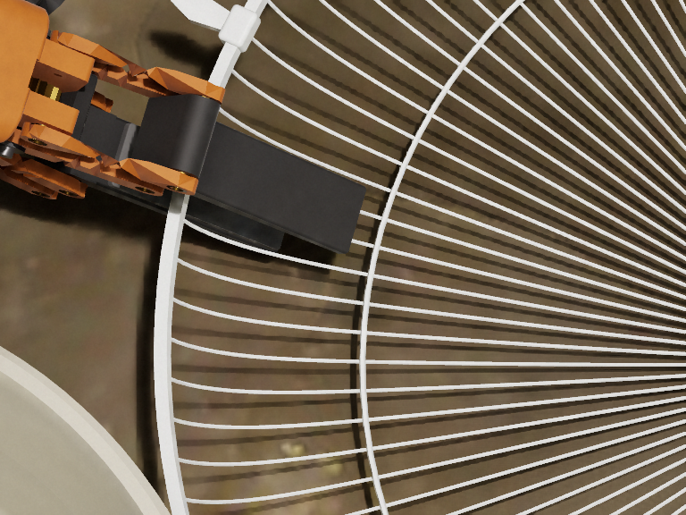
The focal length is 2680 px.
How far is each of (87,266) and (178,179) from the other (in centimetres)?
14.0

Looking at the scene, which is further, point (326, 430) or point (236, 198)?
point (326, 430)

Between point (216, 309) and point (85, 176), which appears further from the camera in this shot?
point (216, 309)

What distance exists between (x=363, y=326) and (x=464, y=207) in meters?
0.060

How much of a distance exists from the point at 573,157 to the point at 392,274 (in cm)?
6.9

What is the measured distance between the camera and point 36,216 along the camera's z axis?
88.9cm

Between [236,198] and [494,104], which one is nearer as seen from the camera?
[236,198]

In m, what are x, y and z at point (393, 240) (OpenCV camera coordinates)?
(0.016, -0.005, 0.867)

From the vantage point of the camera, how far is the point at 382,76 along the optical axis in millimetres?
879

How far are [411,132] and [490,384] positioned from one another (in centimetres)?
9.4

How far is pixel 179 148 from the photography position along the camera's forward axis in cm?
75.2

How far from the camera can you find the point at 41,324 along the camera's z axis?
0.881m

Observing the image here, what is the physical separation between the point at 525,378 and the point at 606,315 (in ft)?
0.107

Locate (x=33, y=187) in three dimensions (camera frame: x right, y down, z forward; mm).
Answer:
(-95, -22, 822)

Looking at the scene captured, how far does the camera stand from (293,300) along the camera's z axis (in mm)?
868

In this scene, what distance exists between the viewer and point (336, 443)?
855 mm

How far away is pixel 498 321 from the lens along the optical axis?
0.835 metres

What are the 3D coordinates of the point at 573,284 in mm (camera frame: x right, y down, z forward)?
(74, 9, 854)

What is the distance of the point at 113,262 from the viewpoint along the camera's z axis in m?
0.881

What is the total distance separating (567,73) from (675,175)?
0.161 ft

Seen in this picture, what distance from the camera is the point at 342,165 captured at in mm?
875
